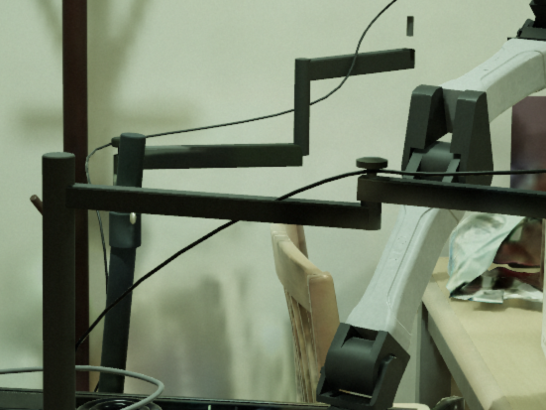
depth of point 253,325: 12.0 feet
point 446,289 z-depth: 11.1 feet
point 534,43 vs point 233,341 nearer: point 534,43
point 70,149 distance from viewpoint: 10.5 feet
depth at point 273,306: 12.0 feet
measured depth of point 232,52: 11.7 feet
